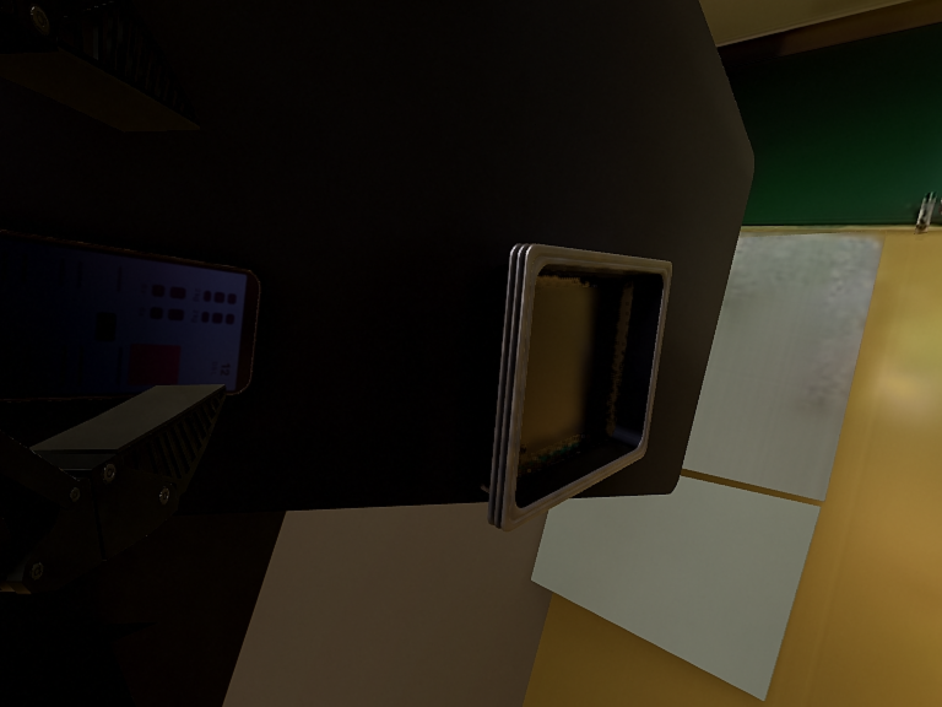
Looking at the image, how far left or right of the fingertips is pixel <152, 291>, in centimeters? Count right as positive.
-5.5

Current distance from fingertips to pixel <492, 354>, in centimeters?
30.2

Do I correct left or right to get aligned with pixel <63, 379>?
left

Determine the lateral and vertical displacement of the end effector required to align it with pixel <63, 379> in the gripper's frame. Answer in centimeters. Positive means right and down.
-8.7, 5.6

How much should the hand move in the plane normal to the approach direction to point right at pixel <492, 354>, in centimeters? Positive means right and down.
15.2, 8.4

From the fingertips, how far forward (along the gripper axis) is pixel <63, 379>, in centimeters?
3.2

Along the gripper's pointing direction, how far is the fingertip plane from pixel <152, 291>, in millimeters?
62

